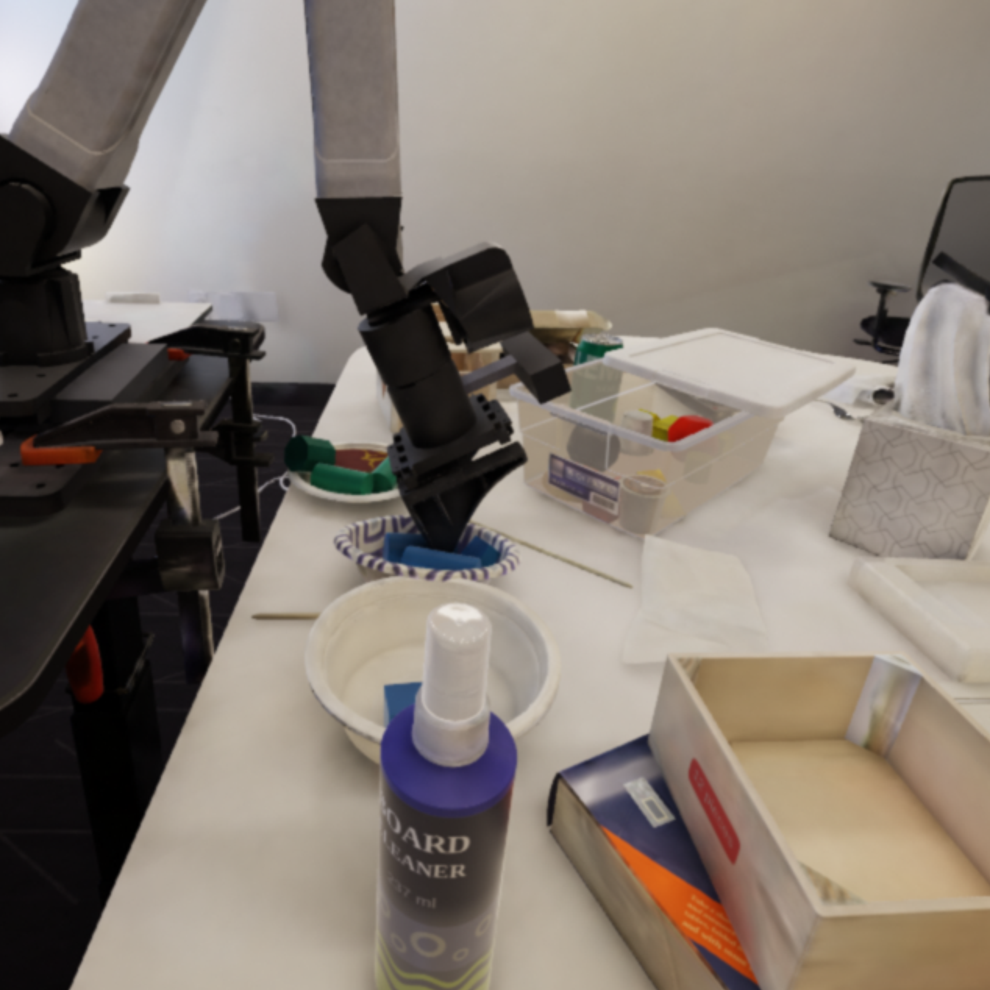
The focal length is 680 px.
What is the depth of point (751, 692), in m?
0.358
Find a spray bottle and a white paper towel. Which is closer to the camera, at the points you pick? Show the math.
Spray bottle: at (452, 929), depth ≈ 25.0 cm
White paper towel: at (686, 616), depth ≈ 53.4 cm
Comparison: 25.0 < 53.4
Answer: spray bottle
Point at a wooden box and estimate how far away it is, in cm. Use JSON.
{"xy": [897, 906], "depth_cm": 23.3}
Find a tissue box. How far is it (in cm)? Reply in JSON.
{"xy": [931, 508], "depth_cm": 61.3}
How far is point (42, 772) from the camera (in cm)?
123.9
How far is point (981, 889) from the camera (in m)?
0.302
